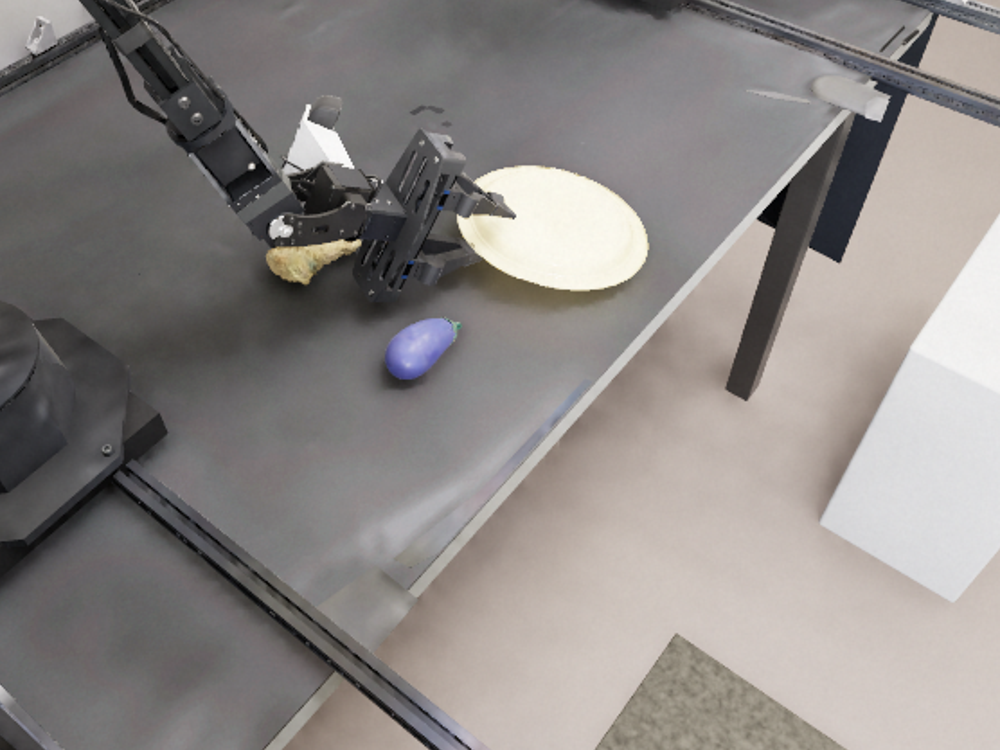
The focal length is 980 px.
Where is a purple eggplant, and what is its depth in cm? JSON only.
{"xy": [410, 348], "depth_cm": 78.2}
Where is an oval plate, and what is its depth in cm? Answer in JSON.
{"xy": [565, 225], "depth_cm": 87.6}
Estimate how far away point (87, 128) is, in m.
1.031
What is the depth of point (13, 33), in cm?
109.7
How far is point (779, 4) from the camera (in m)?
1.163
